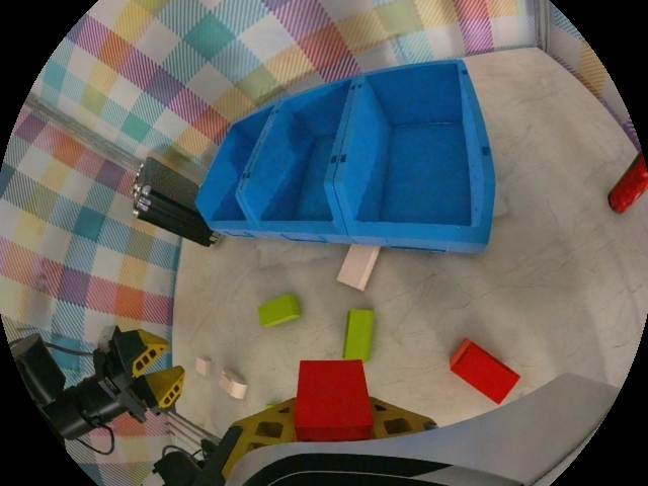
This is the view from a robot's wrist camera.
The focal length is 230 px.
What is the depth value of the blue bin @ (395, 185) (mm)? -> 310 millimeters from the camera.
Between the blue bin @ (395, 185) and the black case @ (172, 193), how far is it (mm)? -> Around 421 millimeters, point to point.
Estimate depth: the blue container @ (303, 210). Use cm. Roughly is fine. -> 38 centimeters from the camera.
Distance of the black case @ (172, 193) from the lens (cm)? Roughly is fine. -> About 39 centimeters from the camera.
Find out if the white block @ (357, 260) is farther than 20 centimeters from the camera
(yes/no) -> yes
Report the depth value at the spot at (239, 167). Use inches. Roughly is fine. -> Maybe 18 inches.
